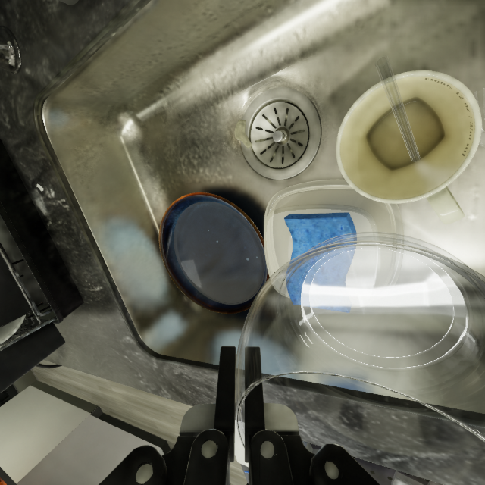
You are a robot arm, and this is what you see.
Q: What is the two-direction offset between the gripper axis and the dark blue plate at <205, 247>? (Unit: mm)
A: 62 millimetres left, 93 millimetres down.
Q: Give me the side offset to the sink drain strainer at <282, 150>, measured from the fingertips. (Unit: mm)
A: 57 millimetres right.
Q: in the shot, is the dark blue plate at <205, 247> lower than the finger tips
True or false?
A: False.
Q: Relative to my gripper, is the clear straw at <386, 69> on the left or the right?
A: Right.
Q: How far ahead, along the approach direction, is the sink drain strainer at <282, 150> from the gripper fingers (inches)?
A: 11.9 inches.
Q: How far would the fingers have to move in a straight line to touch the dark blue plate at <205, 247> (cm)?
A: 33.8 centimetres.
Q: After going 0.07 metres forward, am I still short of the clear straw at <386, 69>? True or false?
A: True.
